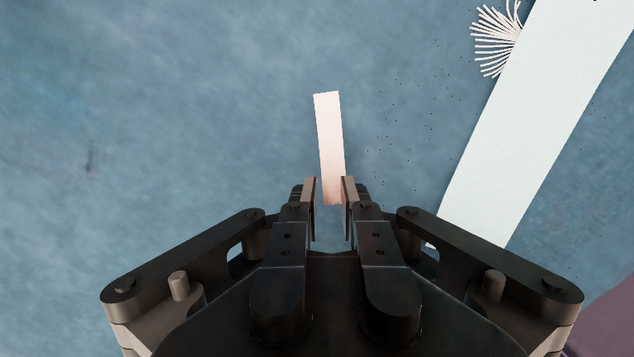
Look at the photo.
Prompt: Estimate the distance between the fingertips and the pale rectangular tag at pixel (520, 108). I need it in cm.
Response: 16.1

